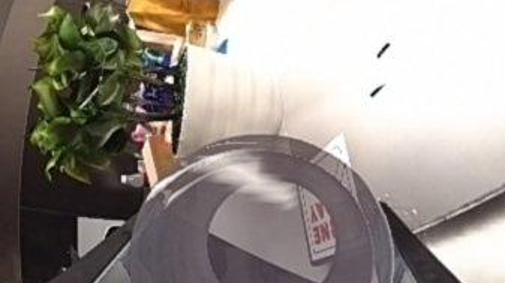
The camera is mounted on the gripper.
Do I correct left or right to get aligned with the green plant at (92, 108)?
Easy: left.
Does the TCP fall short of the green plant at (92, 108) after 20 cm along its heading? Return a boolean.
True
Is 37 cm more than the distance from the fingertips to the laptop at (390, 77)? Return a boolean.
True
